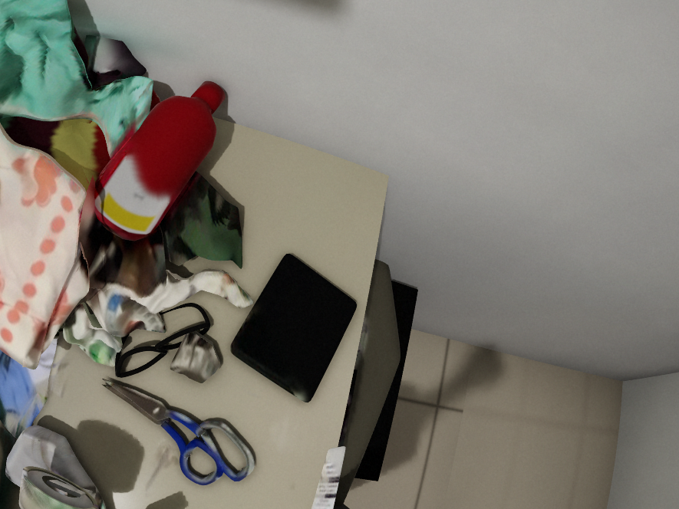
1. How far away from the viewer does the red bottle at (127, 201) sit (millimetres)?
364 millimetres
2. So how far away from us is the brown cloth scrap at (108, 270) in this picture (millimetres)?
383 millimetres
3. What's the length of the vector from the white cloth at (24, 198) to the crumpled grey chunk at (199, 353) (millimetres)?
250 millimetres
4. Give me the depth of the flat black slab at (296, 320). Measure in millimetres.
465 millimetres
5. What's the distance from my viewpoint to the surface at (177, 104) (millimetres)?
409 millimetres
6. Please report the distance between the lens and the crumpled grey chunk at (199, 353). Measure in millimetres.
411 millimetres
